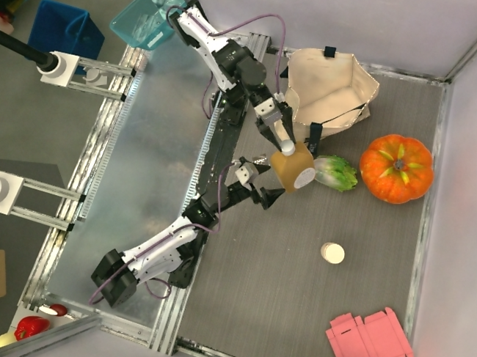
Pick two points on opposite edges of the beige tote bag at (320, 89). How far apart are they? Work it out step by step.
Actual size ≈ 31.4 cm
Opposite edges: (293, 52), (348, 127)
Size in the image = √((348 - 293)² + (127 - 52)²) = 93 px
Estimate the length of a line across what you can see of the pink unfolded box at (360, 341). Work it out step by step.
Actual size ≈ 23.2 cm
Opposite edges: (331, 345), (405, 335)
Size in the image = √((405 - 331)² + (345 - 335)²) = 75 px
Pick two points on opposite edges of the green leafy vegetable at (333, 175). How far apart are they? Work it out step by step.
Actual size ≈ 11.4 cm
Opposite edges: (329, 186), (341, 157)
Size in the image = √((341 - 329)² + (186 - 157)²) = 31 px
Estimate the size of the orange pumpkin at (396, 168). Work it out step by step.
Actual size ≈ 22.7 cm
Opposite edges: (362, 179), (432, 158)
Size in the image = √((432 - 362)² + (179 - 158)²) = 73 px
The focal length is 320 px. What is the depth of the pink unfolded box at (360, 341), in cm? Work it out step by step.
Depth = focal length × actual size / size in the image = 320 × 23.2 / 75 = 99.0 cm
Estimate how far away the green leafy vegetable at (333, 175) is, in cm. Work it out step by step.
Depth = focal length × actual size / size in the image = 320 × 11.4 / 31 = 117.7 cm
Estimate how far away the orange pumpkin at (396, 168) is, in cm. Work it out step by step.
Depth = focal length × actual size / size in the image = 320 × 22.7 / 73 = 99.5 cm
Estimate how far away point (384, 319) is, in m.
1.035
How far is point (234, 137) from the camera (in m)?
1.247
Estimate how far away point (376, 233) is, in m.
1.113
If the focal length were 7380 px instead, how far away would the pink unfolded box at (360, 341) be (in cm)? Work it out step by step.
Depth = focal length × actual size / size in the image = 7380 × 23.2 / 75 = 2282.9 cm
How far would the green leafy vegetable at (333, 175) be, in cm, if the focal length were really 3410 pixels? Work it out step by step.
Depth = focal length × actual size / size in the image = 3410 × 11.4 / 31 = 1254.0 cm
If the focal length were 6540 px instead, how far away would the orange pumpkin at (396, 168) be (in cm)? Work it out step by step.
Depth = focal length × actual size / size in the image = 6540 × 22.7 / 73 = 2033.7 cm
